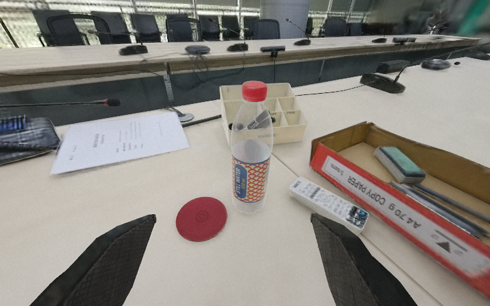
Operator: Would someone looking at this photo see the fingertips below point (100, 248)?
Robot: no
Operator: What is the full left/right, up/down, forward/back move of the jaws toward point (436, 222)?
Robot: right: 11.1 inches, down: 5.1 inches and forward: 5.2 inches
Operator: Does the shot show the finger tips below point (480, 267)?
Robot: no
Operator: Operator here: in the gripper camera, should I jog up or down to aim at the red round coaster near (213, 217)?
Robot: down
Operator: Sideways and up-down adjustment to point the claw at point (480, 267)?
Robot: right: 12.3 inches and down: 6.5 inches
